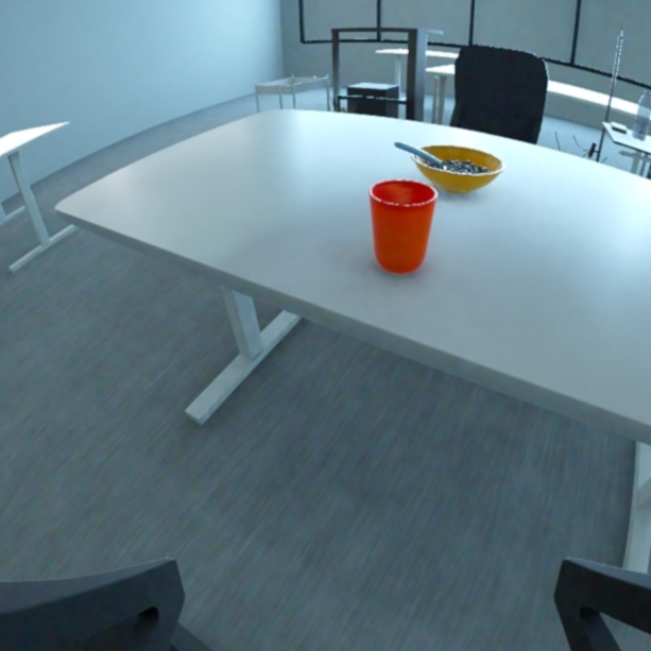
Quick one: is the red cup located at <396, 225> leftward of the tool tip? Nope.
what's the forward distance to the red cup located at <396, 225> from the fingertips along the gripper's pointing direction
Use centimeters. 29.9 centimeters.
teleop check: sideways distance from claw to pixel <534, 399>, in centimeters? 14.3 centimeters right.
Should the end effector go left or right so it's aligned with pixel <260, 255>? Left.
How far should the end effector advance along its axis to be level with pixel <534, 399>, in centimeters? 23.8 centimeters.
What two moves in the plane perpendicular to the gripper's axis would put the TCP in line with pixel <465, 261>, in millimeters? 112 millimeters right, then 129 millimeters up.
